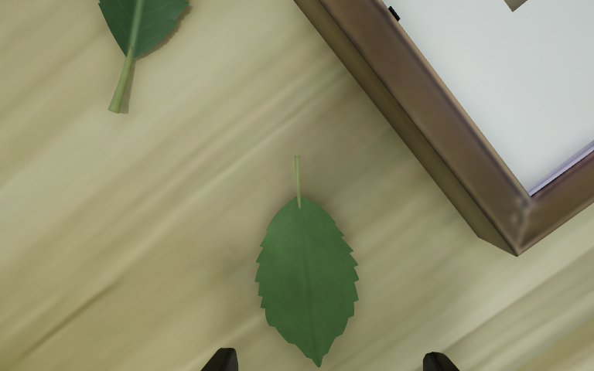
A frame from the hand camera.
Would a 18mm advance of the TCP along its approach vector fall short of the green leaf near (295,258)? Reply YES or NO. YES.
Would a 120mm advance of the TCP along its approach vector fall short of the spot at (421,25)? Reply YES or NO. NO.
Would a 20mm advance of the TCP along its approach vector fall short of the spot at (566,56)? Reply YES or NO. YES.
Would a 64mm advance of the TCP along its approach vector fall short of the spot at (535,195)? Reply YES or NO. NO.
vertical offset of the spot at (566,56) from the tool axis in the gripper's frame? Up: 82mm.
